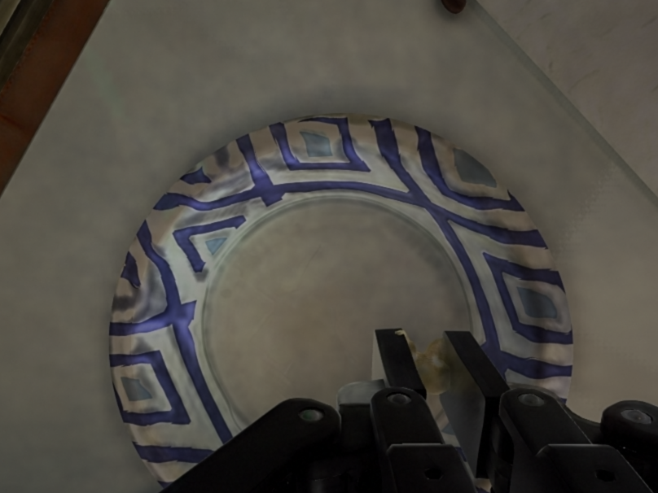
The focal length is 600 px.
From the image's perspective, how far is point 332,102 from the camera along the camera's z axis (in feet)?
0.748

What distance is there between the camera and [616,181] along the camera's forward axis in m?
0.224

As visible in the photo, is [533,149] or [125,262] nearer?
[125,262]

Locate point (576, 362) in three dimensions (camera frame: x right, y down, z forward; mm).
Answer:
(91, 43, 226)

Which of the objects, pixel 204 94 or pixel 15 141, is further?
pixel 15 141

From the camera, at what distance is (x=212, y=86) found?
23.0cm

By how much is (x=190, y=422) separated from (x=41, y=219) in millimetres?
102

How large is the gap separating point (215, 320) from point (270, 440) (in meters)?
0.127

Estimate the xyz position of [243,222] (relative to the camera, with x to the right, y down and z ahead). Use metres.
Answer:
(-0.032, -0.009, 0.219)

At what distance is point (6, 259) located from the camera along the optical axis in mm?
236

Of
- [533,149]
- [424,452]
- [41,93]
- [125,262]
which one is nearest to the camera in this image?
[424,452]

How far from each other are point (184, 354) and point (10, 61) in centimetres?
18.4

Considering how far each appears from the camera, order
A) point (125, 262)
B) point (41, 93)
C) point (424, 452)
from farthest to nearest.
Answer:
point (41, 93) > point (125, 262) > point (424, 452)

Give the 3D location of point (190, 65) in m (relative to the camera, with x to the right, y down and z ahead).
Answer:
(-0.054, -0.070, 0.230)

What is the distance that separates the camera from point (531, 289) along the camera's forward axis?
19.0 cm

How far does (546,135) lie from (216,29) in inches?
5.12

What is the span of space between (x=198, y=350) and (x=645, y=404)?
151mm

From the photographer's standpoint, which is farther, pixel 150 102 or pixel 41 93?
pixel 41 93

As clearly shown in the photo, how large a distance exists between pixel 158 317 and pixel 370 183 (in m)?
0.087

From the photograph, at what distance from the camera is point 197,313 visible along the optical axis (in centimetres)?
22.3

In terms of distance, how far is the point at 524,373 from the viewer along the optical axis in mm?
195

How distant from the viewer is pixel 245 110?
0.230 meters

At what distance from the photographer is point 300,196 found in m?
0.220
